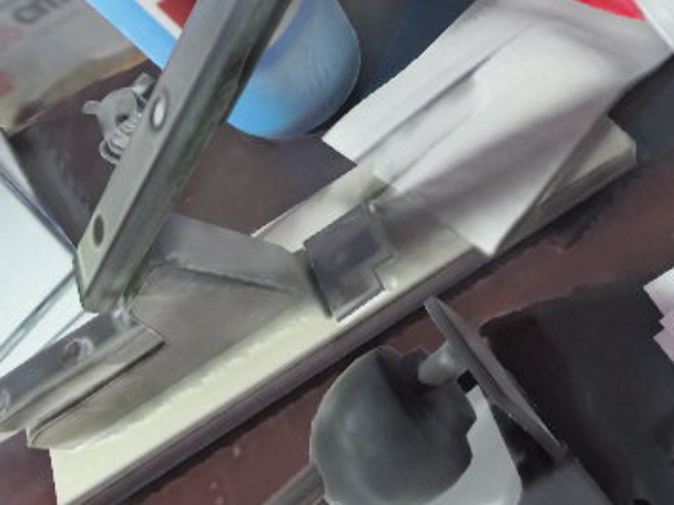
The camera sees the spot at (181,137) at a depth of 14.7 centimetres.
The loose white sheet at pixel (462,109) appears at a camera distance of 22.9 centimetres.
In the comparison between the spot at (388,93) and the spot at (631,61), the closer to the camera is the spot at (631,61).
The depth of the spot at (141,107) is 33.1 centimetres.
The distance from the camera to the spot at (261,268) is 21.7 centimetres.
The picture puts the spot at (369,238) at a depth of 22.7 centimetres.
